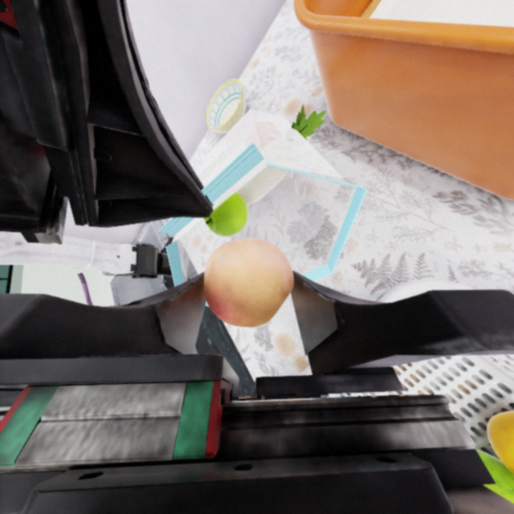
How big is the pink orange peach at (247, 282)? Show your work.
Physical size: about 6.8 cm
Endpoints: (203, 282), (293, 282)
Size in pixels = 293 - 203 = 90 px
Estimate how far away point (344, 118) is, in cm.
26.2
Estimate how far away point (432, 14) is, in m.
0.195
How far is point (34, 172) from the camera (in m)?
0.065
